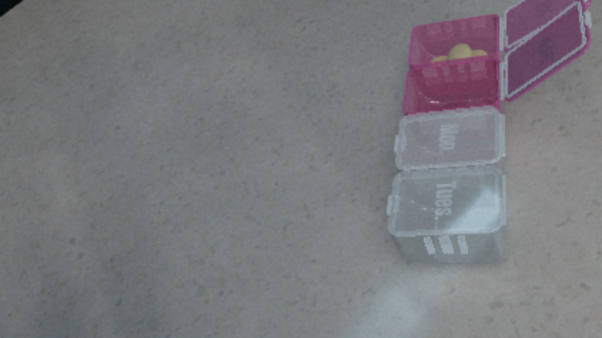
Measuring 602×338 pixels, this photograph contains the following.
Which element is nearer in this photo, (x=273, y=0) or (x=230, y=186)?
(x=230, y=186)

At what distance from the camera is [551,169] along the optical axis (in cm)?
24.2

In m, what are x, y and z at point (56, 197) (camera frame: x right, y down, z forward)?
(-0.128, 0.015, 0.335)

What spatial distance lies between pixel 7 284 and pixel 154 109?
11.7 centimetres

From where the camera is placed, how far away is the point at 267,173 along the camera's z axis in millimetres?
293

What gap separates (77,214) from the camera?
1.050 feet

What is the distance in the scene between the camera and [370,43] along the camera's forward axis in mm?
327

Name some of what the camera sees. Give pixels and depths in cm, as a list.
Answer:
- plastic pill container (470, 191): 21.9 cm

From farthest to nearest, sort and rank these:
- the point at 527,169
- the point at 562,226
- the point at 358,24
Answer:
the point at 358,24 → the point at 527,169 → the point at 562,226

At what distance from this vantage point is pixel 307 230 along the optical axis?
0.264 m

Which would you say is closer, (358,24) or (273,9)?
(358,24)

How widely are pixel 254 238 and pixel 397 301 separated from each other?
7.1cm

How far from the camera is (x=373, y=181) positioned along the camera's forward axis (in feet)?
0.880

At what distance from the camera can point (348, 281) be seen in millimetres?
241

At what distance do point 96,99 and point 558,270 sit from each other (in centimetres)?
27.8

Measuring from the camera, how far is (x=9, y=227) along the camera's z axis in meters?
0.332

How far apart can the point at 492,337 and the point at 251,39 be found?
0.733 ft

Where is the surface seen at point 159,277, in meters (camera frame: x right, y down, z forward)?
(-0.061, 0.047, 0.276)
